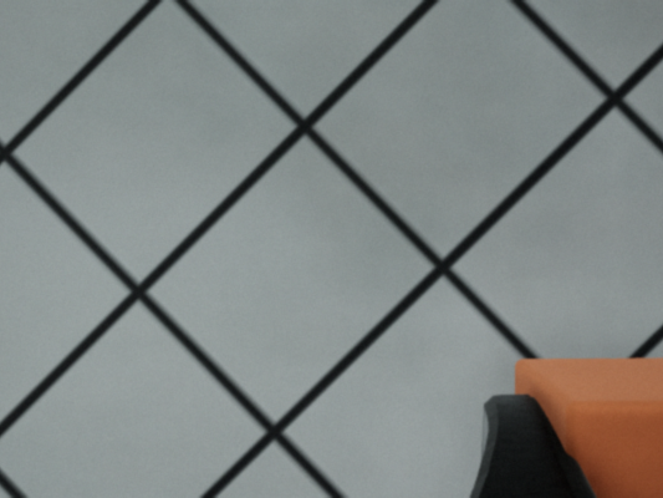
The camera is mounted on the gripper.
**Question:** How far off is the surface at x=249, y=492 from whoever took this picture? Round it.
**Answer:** 18 centimetres

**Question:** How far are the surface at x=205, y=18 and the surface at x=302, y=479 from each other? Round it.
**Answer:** 9 centimetres

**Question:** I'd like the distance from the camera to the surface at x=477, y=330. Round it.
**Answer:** 18 centimetres

